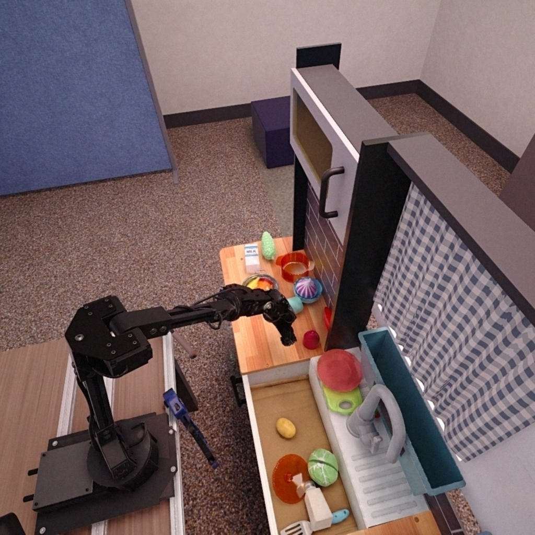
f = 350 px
Q: Which of the green bumpy vegetable @ (269,253) and the microwave door @ (320,162) is at the greater distance from the camera?
A: the green bumpy vegetable
Q: To pick up the pink plate @ (344,370), how wide is it across?
A: Just about 97 mm.
